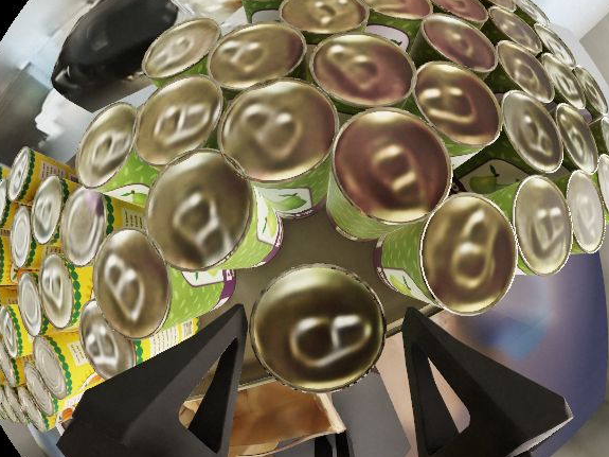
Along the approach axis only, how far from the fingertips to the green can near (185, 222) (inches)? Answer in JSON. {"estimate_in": 0.6}
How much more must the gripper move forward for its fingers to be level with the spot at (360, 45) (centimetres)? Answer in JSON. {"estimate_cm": 7.3}
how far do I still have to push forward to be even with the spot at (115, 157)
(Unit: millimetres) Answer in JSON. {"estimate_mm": 36}
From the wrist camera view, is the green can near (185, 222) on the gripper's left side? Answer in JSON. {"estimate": true}
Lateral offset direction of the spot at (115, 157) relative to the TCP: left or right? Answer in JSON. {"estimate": "left"}
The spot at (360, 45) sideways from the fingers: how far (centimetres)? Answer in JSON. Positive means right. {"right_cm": 1.9}
